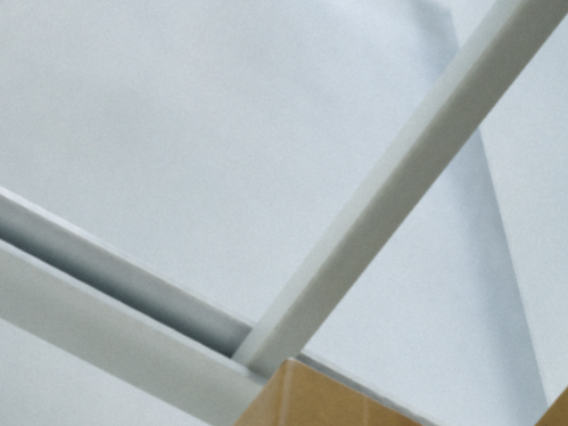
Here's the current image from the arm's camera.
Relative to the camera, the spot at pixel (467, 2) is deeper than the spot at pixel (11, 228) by 0.806 meters.
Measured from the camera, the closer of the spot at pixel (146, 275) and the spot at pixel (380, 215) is the spot at pixel (380, 215).
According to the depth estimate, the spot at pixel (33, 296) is 0.429 meters from the camera.
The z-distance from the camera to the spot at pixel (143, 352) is 0.440 meters.
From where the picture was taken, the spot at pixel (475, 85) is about 0.385 meters away.
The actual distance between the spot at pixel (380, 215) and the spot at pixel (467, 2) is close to 0.911 meters.
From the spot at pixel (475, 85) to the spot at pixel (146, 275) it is 0.173 meters.
